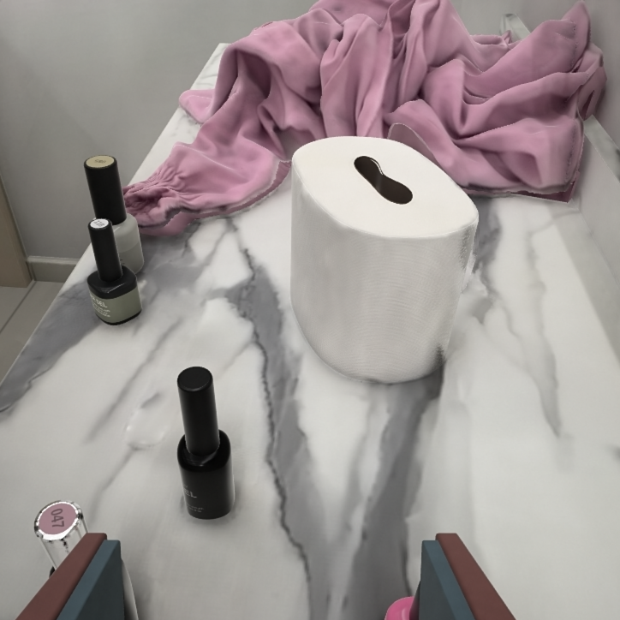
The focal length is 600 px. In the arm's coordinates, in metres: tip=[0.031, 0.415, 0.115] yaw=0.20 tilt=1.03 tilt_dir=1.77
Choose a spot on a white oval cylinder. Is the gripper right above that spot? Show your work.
White oval cylinder: pixel (359, 271)
Spot straight below the gripper: below the image
Offset right in the image ≈ 0.042 m
Offset up in the image ≈ 0.205 m
Image right, in the arm's axes = (cos(yaw), sin(yaw)) = (cos(0.20), sin(0.20)) = (0.980, 0.199)
Image up, in the arm's axes = (-sin(yaw), cos(yaw)) = (-0.199, 0.980)
Move = offset right × image right + offset up × image up = 0.042 × (0.980, 0.199) + 0.205 × (-0.199, 0.980) = (0.000, 0.209) m
Goal = tip + move = (0.031, 0.415) + (0.000, 0.209) = (0.031, 0.624) m
Length of the move = √(0.000² + 0.209²) = 0.209 m
Lined up (within 0.02 m)? 0.209 ≥ 0.02, so no
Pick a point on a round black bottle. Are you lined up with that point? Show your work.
Round black bottle: pixel (211, 491)
Spot straight below the gripper: below the image
Offset right in the image ≈ -0.032 m
Offset up in the image ≈ 0.103 m
Image right, in the arm's axes = (cos(yaw), sin(yaw)) = (cos(0.20), sin(0.20)) = (0.980, 0.199)
Image up, in the arm's axes = (-sin(yaw), cos(yaw)) = (-0.199, 0.980)
Move = offset right × image right + offset up × image up = -0.032 × (0.980, 0.199) + 0.103 × (-0.199, 0.980) = (-0.052, 0.095) m
Goal = tip + move = (0.031, 0.415) + (-0.052, 0.095) = (-0.021, 0.510) m
Length of the move = √((-0.052)² + 0.095²) = 0.108 m
Lined up (within 0.02 m)? 0.108 ≥ 0.02, so no
